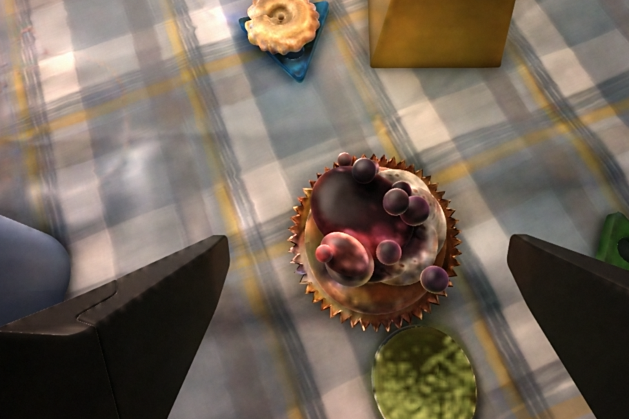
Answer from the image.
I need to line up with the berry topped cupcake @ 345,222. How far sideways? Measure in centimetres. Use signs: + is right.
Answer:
-0.7
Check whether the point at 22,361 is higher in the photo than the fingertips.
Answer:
no
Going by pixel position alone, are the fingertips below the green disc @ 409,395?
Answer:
no
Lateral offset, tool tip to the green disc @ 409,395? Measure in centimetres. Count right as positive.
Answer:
2.0
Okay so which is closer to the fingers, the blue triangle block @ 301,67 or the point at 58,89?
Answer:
blue triangle block @ 301,67
